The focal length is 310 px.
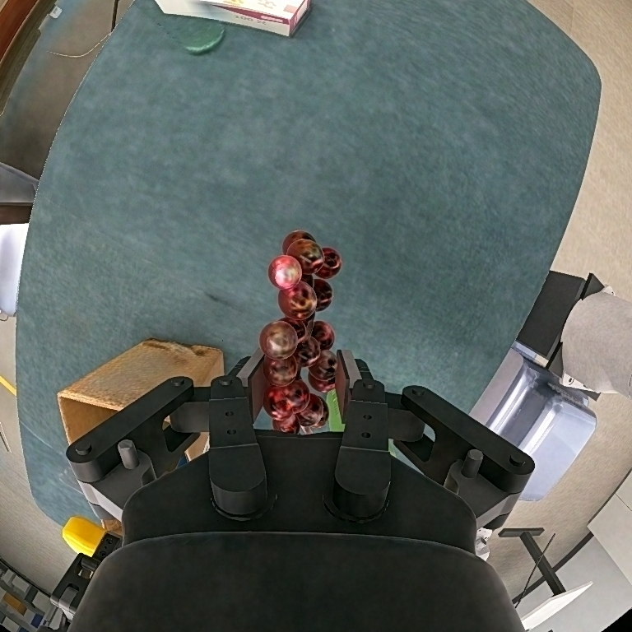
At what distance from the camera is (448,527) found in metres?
0.052

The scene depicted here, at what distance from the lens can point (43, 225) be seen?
30.5cm

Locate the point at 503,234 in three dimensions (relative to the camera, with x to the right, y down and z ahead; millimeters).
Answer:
(237, -103, 335)

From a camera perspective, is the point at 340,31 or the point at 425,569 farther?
the point at 340,31

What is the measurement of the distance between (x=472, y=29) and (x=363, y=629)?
0.527 metres

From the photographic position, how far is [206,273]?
336 millimetres

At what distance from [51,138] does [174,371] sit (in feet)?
4.856

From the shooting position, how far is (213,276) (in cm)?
33.7

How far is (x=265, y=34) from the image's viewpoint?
0.260m

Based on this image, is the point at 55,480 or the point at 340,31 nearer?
the point at 340,31

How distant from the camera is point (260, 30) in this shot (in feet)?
0.848

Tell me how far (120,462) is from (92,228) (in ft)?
1.203

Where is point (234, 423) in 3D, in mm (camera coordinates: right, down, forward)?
(-22, 29, 79)

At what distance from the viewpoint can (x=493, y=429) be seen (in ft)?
1.534

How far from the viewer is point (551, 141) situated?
0.982 feet

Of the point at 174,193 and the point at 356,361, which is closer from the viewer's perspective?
the point at 356,361

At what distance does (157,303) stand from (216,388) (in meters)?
0.285
